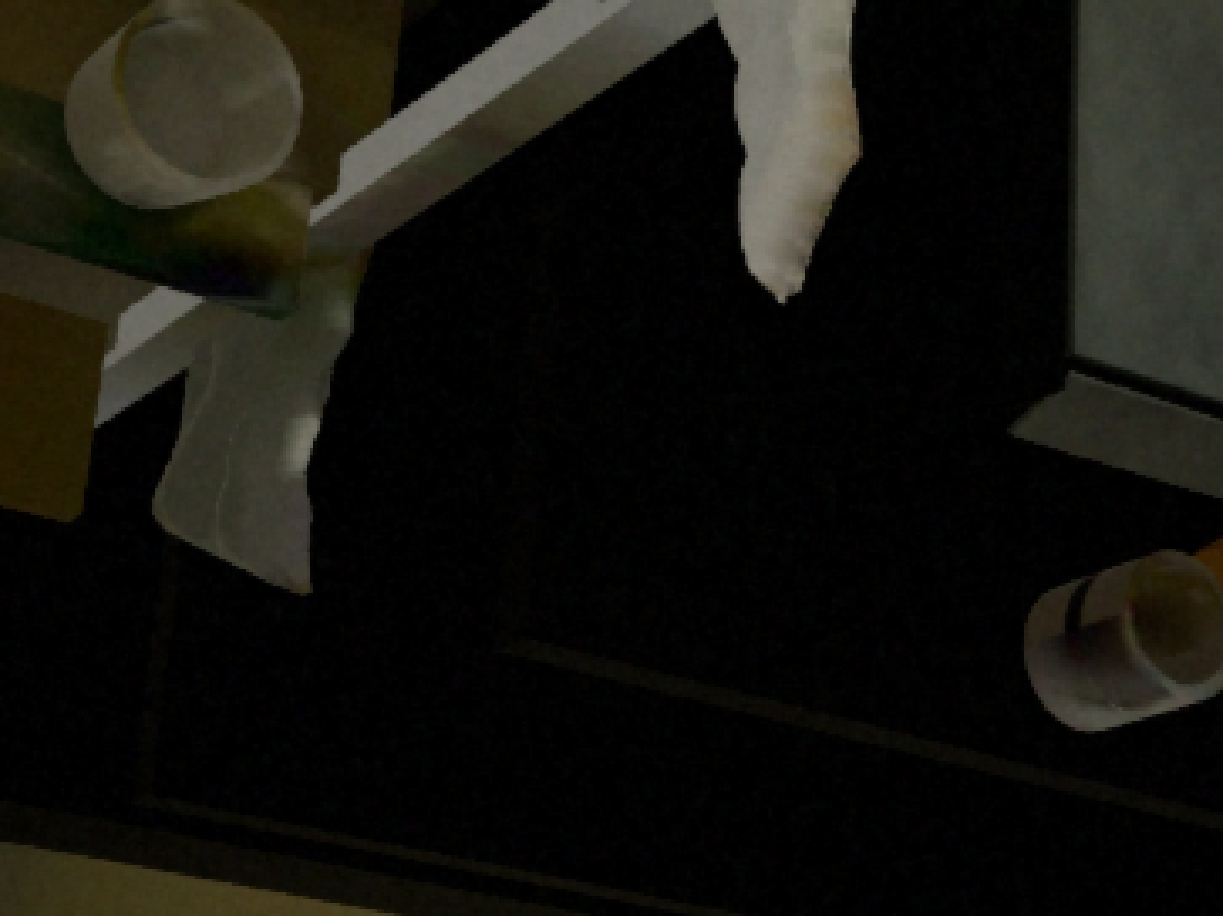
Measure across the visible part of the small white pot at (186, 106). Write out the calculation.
Physical size: about 10.7 cm
Opposite edges: (67, 130), (296, 69)
Size in pixels = sqrt((296 - 67)^2 + (130 - 69)^2) = 237 px
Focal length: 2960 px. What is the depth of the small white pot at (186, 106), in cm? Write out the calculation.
Distance = focal length * physical size / size in pixels = 2960 * 10.7 / 237 = 133.6 cm
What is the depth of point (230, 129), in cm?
140.1
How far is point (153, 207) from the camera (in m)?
1.376
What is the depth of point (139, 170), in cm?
132.5
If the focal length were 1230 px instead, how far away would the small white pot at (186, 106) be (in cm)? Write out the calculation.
Distance = focal length * physical size / size in pixels = 1230 * 10.7 / 237 = 55.5 cm
